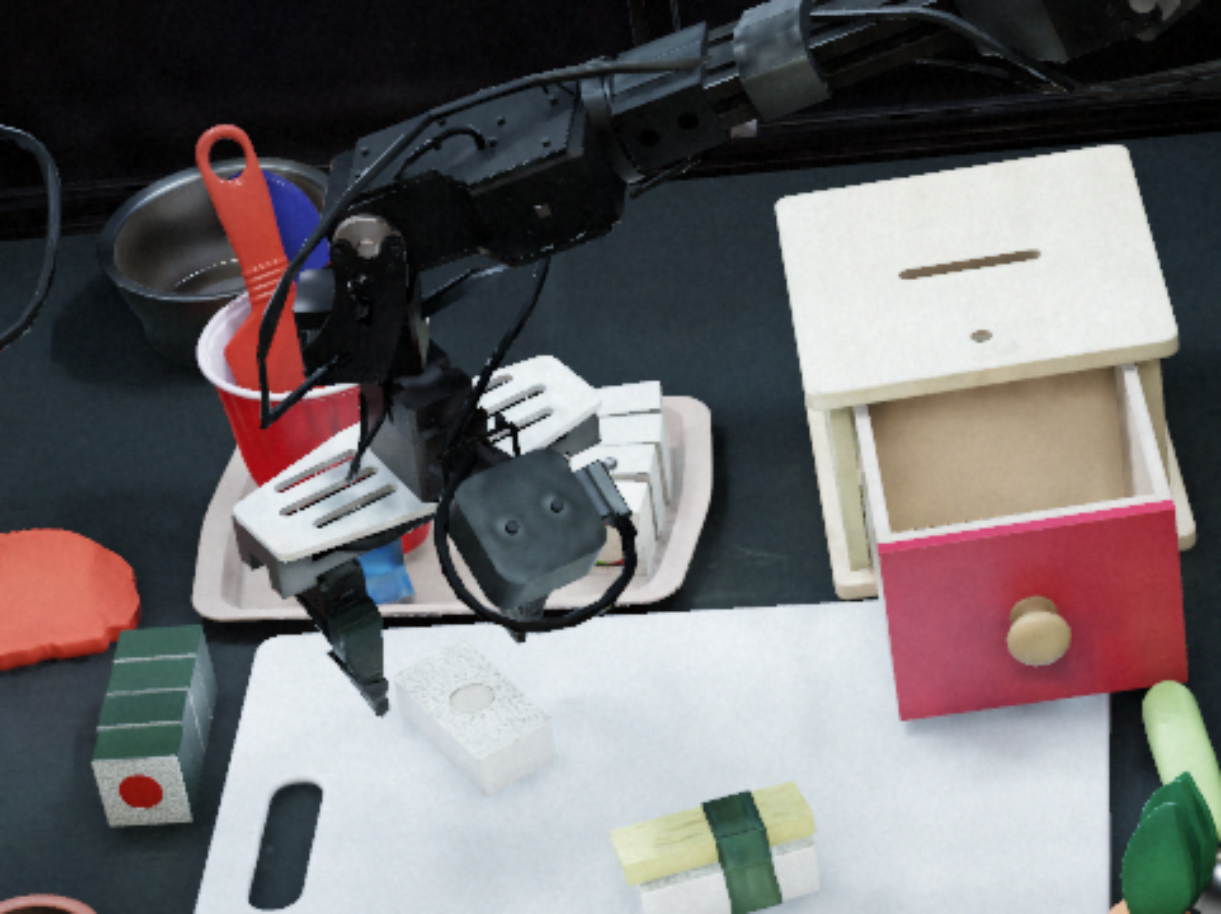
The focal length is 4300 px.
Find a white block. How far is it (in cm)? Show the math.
Location: (440, 694)
Opposite edges: (439, 753), (509, 683)
Apparent size = sqrt((509 - 439)^2 + (753 - 683)^2) = 99 px
Physical size ≈ 4.1 cm
Depth = focal length * physical size / apparent size = 4300 * 4.1 / 99 = 178.1 cm
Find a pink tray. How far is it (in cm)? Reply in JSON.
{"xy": [684, 521], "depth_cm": 185.8}
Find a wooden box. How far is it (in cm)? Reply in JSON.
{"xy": [988, 582], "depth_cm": 168.4}
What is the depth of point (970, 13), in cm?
149.8
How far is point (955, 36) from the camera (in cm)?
151.3
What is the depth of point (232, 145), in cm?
214.7
